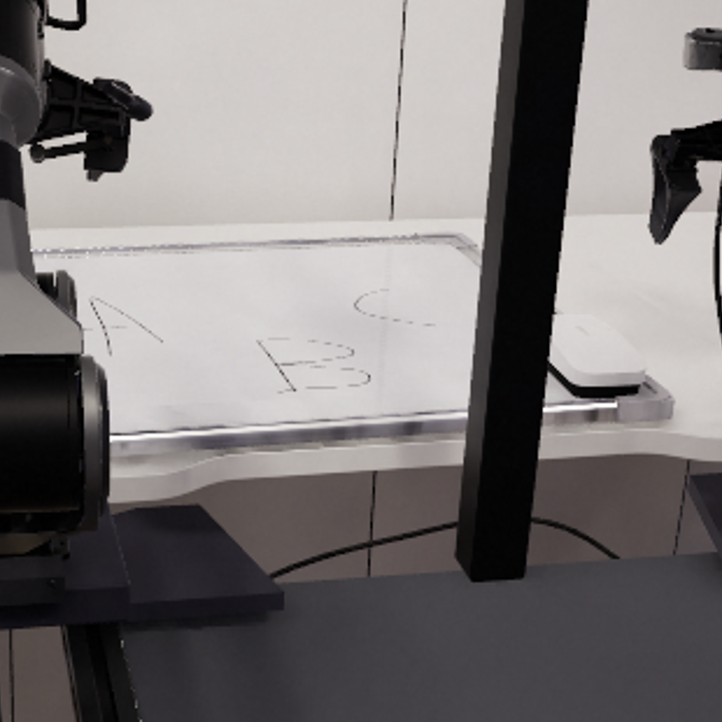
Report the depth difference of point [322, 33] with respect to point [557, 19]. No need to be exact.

Depth difference is 71cm.

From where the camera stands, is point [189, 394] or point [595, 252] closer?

That would be point [189, 394].

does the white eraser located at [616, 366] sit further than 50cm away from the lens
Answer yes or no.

yes

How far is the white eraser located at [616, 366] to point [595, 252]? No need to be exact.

Close to 44cm.

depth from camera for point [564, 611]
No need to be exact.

Its depth is about 95cm.

